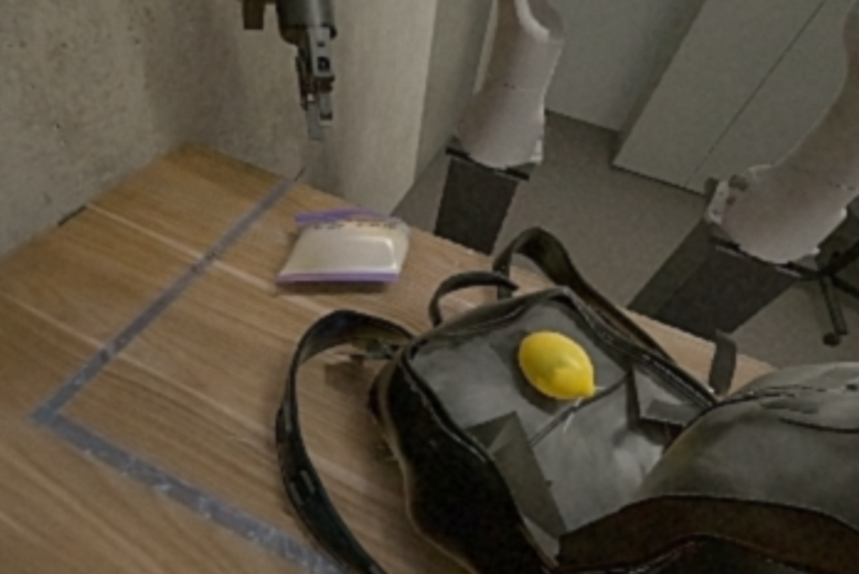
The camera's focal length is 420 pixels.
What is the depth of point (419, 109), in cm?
187.2
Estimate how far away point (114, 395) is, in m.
0.468
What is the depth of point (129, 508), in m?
0.403
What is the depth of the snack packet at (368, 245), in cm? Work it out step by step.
Physical span ≈ 15.4 cm
Edge pixels: (295, 245), (408, 245)
Span in the image = 408 - 295 = 113 px
Depth = focal length × physical span / span in the image = 420 × 15.4 / 113 = 57.2 cm
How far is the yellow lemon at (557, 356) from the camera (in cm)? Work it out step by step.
Physical span ≈ 6.3 cm
Edge pixels: (557, 333), (557, 398)
Span in the image = 398 - 333 = 65 px
Depth = focal length × physical span / span in the image = 420 × 6.3 / 65 = 40.7 cm
